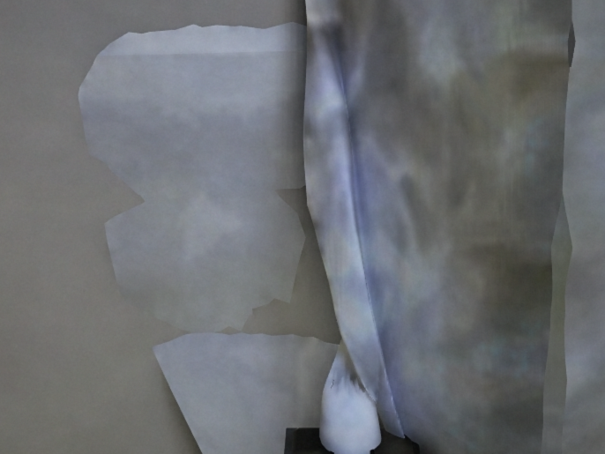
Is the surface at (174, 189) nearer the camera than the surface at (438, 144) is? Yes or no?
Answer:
No
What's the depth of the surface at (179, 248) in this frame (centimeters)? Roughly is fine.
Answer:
20 cm
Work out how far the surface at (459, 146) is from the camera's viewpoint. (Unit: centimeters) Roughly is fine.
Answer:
15 cm
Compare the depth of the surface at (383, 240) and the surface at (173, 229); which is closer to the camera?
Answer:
The surface at (383, 240)
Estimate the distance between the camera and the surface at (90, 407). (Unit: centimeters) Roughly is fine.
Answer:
21 cm
